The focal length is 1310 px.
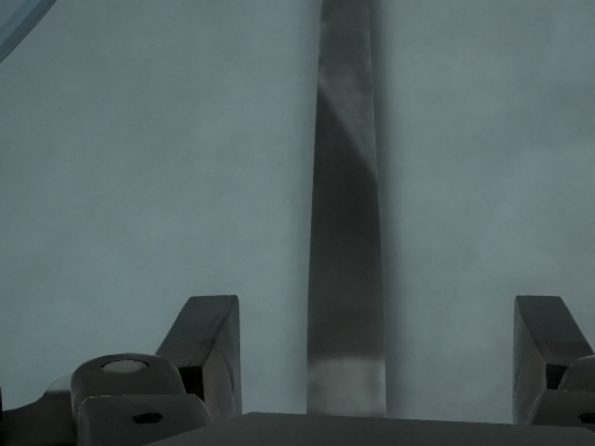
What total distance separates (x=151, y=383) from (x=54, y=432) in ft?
0.041

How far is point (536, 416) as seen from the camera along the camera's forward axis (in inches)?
4.53

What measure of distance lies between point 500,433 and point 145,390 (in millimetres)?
85

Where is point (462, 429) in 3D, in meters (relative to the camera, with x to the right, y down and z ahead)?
(0.007, 0.009, 0.057)

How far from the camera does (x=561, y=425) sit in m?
0.113

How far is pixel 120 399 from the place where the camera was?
0.122 m

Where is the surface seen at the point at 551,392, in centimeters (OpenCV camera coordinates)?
(2.4, 1.6, 12.1)

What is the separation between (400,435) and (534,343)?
0.358ft

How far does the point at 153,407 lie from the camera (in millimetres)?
119

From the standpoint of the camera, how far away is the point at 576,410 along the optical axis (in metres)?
0.116

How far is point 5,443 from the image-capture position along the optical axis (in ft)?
0.462

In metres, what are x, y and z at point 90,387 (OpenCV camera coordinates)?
(-0.022, 0.017, 0.138)

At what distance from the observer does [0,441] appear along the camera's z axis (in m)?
0.141

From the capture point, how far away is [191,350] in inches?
6.38

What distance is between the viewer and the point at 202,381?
0.154 meters
